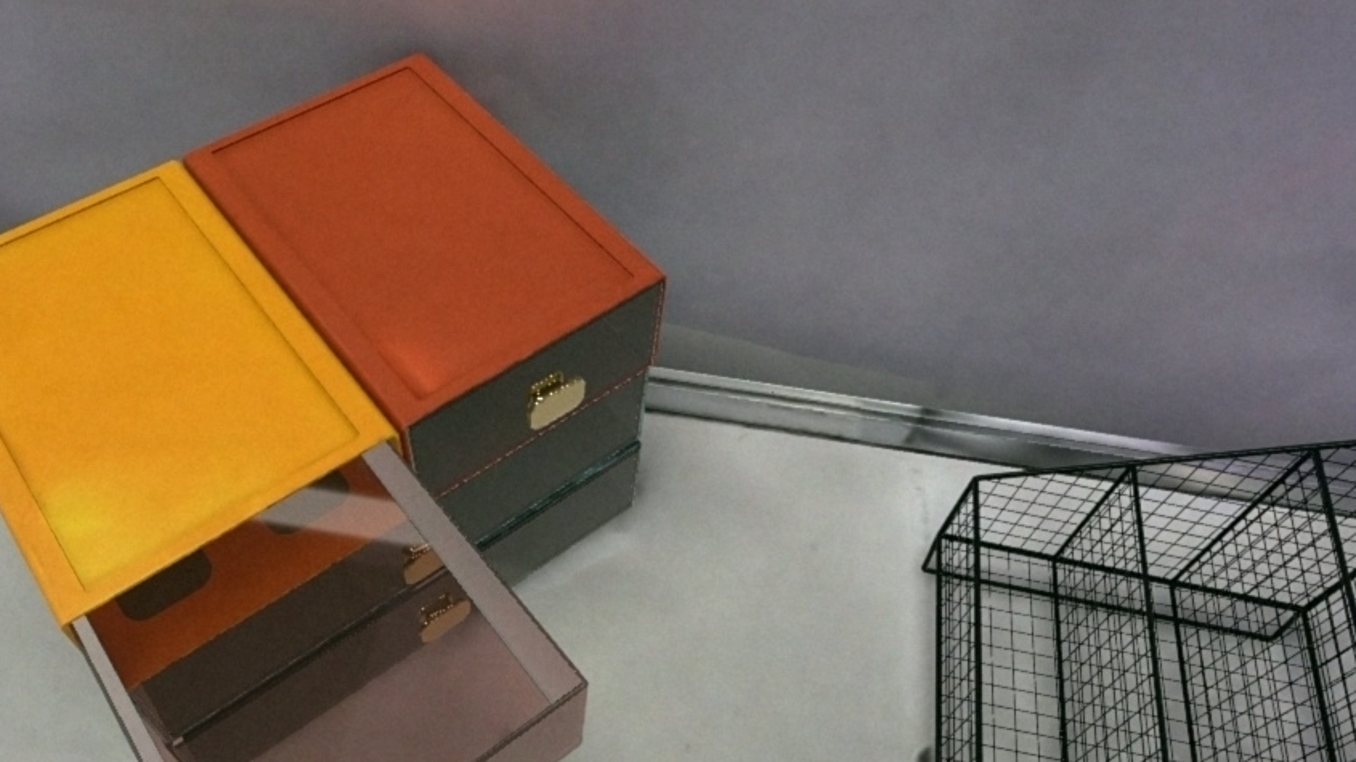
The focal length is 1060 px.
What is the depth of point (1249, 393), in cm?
79.4
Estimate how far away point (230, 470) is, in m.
0.48
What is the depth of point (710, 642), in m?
0.68
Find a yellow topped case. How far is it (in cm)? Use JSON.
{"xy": [219, 624], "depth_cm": 51.5}
